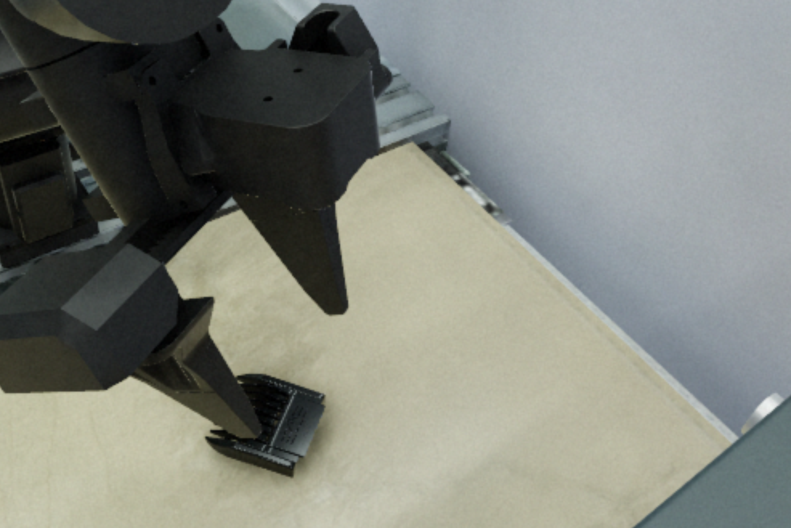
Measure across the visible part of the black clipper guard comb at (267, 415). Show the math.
Real size ≈ 4.9 cm
Endpoints: (251, 465), (280, 379)
Apparent size = √((280 − 251)² + (465 − 379)²) = 91 px
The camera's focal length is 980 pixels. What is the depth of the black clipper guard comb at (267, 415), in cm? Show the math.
Distance = focal length × real size / apparent size = 980 × 4.9 / 91 = 52.8 cm
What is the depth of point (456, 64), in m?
0.67
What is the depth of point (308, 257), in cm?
41.8
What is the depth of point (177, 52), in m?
0.33
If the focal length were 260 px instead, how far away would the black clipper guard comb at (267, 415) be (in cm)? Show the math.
Distance = focal length × real size / apparent size = 260 × 4.9 / 91 = 14.0 cm
